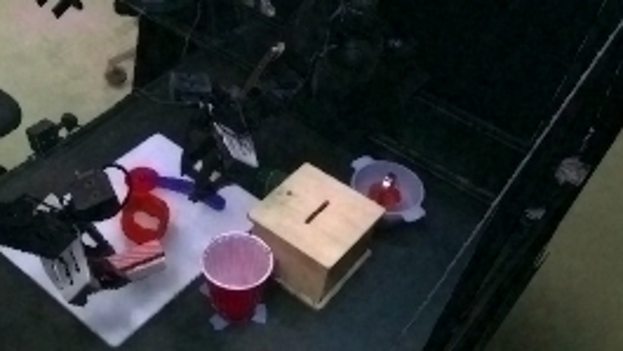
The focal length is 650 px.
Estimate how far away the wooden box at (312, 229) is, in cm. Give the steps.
Actual size ≈ 18.5 cm
Endpoints: (275, 283), (343, 184)
Size in pixels = √((343 − 275)² + (283 − 184)²) = 120 px
Depth = focal length × actual size / size in pixels = 650 × 18.5 / 120 = 100.2 cm
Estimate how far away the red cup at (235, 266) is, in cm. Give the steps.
Actual size ≈ 12.9 cm
Endpoints: (235, 233), (235, 322)
Size in pixels = 322 − 233 = 89 px
Depth = focal length × actual size / size in pixels = 650 × 12.9 / 89 = 94.2 cm
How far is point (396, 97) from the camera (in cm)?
125.6
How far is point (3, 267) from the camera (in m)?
1.000
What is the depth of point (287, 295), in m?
0.998
